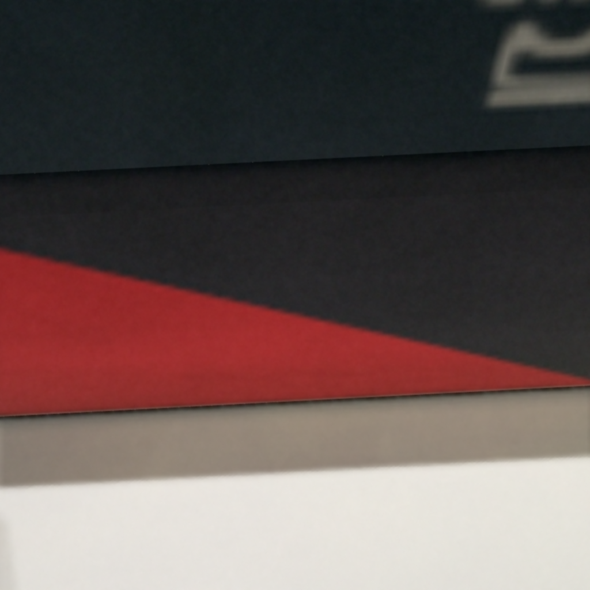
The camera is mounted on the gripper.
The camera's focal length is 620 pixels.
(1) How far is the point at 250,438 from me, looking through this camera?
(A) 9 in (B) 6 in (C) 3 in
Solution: (B)
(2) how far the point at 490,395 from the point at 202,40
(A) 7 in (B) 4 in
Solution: (B)
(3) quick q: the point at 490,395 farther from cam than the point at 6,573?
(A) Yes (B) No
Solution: (A)
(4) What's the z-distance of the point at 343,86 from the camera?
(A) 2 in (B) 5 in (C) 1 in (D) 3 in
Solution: (D)
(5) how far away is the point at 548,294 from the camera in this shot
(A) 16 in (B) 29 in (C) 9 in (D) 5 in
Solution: (D)
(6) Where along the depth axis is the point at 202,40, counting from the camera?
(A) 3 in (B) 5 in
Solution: (A)
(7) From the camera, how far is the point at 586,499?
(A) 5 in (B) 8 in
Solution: (A)
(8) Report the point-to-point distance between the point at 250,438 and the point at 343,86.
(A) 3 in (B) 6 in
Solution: (A)
